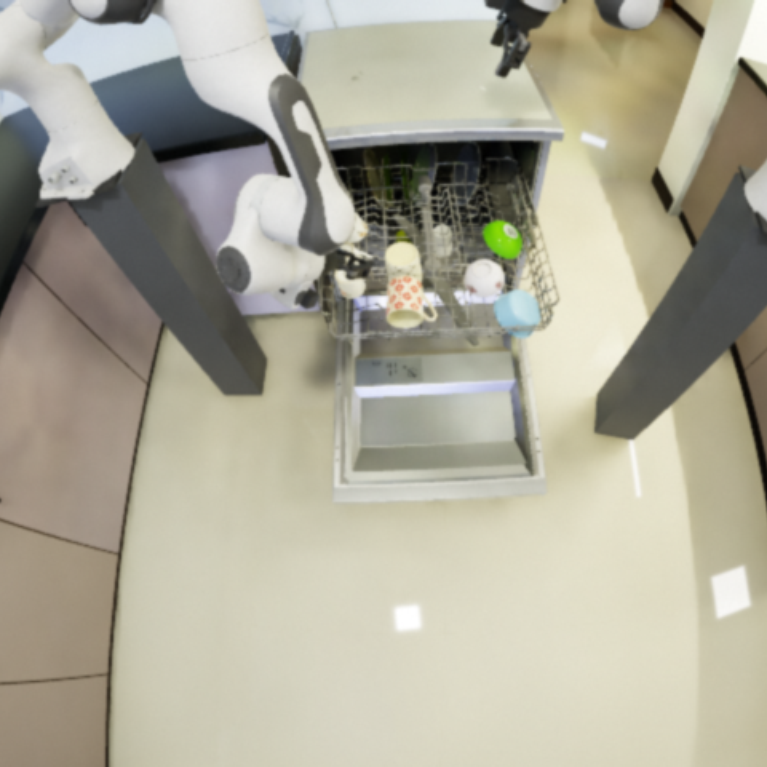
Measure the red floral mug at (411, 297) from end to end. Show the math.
True size ≈ 11.6 cm
Opposite edges: (411, 276), (411, 327)
Apparent size = 327 - 276 = 51 px
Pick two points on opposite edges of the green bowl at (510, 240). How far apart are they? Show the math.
True size ≈ 10.4 cm
Opposite edges: (488, 223), (518, 254)
Apparent size = sqrt((518 - 488)^2 + (254 - 223)^2) = 43 px
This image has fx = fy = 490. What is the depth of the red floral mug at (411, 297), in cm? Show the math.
Depth = focal length * true size / apparent size = 490 * 11.6 / 51 = 111.5 cm
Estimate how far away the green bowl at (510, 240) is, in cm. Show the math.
Depth = focal length * true size / apparent size = 490 * 10.4 / 43 = 118.5 cm
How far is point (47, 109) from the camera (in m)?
0.637
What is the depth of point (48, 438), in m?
1.122
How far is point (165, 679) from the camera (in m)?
1.275
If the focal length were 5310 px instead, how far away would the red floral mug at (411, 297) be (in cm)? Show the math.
Depth = focal length * true size / apparent size = 5310 * 11.6 / 51 = 1207.8 cm
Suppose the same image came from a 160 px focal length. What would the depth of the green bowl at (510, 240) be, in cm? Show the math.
Depth = focal length * true size / apparent size = 160 * 10.4 / 43 = 38.7 cm
